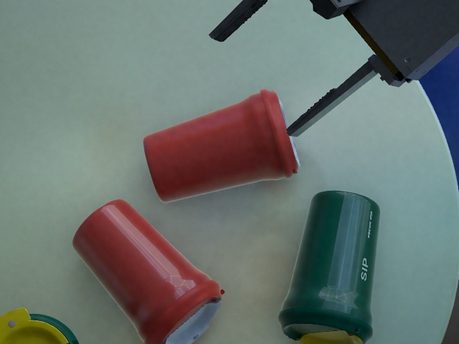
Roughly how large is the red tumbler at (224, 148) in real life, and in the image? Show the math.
Actual size ≈ 12.0 cm
Edges: (149, 171), (272, 134)
Apparent size = √((272 - 149)² + (171 - 134)²) = 128 px
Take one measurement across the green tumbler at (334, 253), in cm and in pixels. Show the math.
Actual size ≈ 7.2 cm
Edges: (299, 247), (375, 262)
Apparent size = √((375 - 299)² + (262 - 247)²) = 77 px
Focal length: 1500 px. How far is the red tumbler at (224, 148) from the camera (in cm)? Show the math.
Depth = focal length × actual size / apparent size = 1500 × 12.0 / 128 = 140.6 cm
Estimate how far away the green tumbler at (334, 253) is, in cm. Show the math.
Depth = focal length × actual size / apparent size = 1500 × 7.2 / 77 = 140.3 cm
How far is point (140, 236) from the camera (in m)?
1.375
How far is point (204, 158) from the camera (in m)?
1.393
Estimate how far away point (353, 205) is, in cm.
139.0
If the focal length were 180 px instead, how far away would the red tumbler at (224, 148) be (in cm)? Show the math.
Depth = focal length × actual size / apparent size = 180 × 12.0 / 128 = 16.9 cm
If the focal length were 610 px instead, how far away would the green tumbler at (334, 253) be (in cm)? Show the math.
Depth = focal length × actual size / apparent size = 610 × 7.2 / 77 = 57.0 cm
